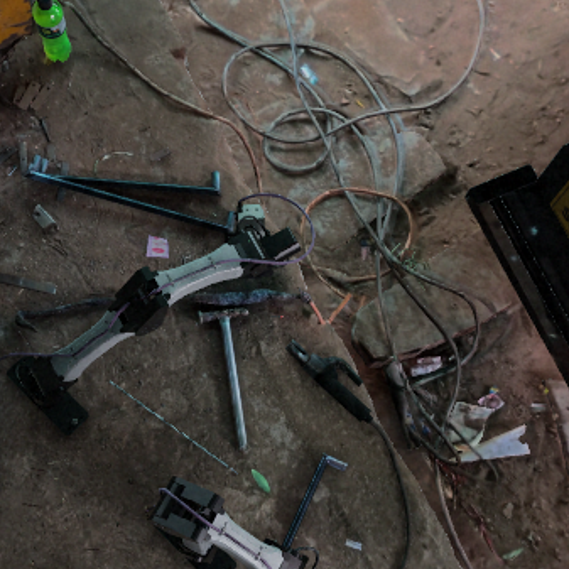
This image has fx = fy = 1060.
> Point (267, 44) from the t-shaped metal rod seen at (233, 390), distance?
1.04 m
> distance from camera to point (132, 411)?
2.32 m
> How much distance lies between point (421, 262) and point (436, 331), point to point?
0.19 m
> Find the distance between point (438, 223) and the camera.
2.75 m
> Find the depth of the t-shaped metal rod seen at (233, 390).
2.33 m
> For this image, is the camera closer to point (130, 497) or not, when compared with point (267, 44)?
yes
